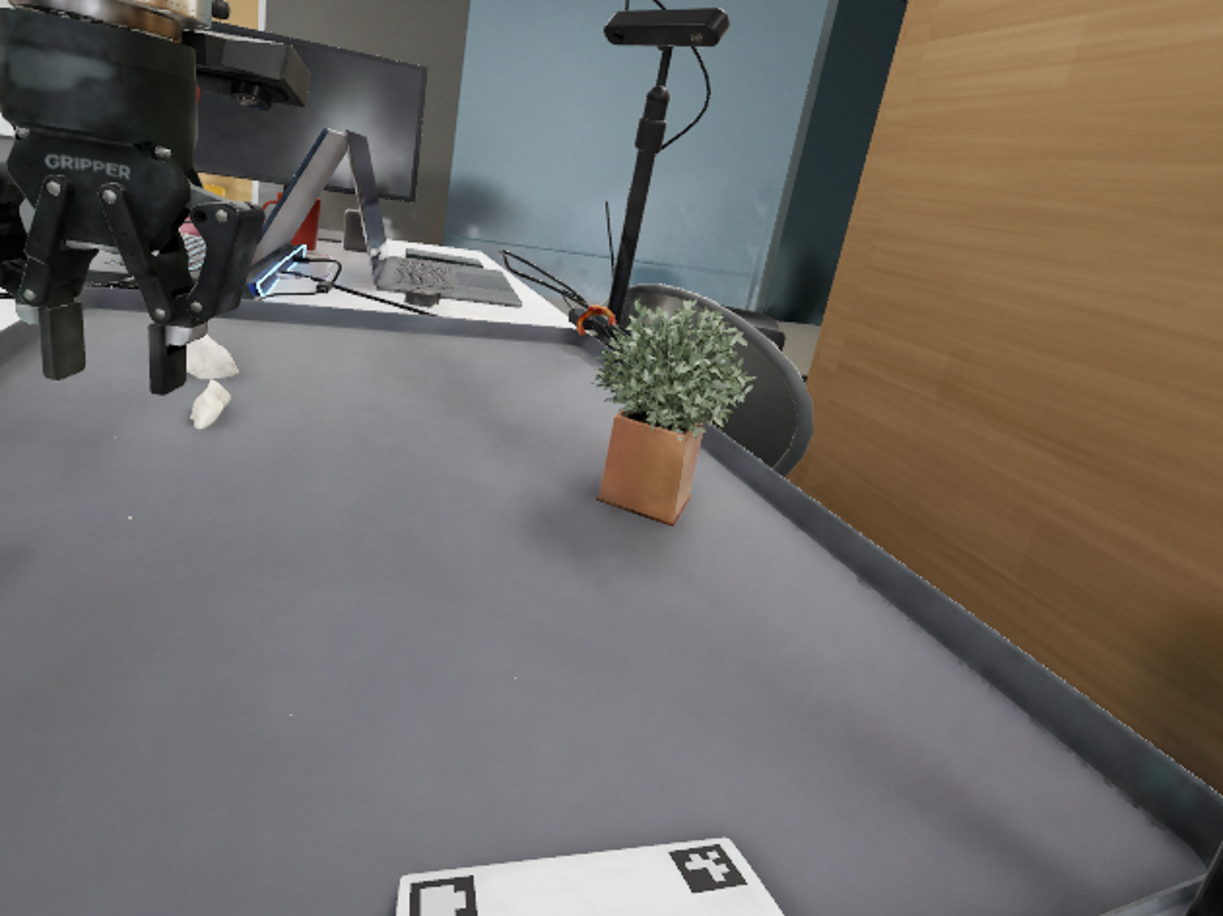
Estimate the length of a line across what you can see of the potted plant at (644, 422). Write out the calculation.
Real size ≈ 16.3 cm
Edges: (600, 502), (708, 310)
Size in the image = sqrt((708 - 600)^2 + (502 - 310)^2) = 220 px
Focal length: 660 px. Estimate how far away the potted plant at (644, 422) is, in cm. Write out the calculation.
Distance = focal length * real size / size in the image = 660 * 16.3 / 220 = 48.9 cm
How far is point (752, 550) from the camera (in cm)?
45.8
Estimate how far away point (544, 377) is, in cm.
77.5
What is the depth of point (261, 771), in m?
0.24
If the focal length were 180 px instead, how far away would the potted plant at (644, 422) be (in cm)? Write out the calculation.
Distance = focal length * real size / size in the image = 180 * 16.3 / 220 = 13.3 cm
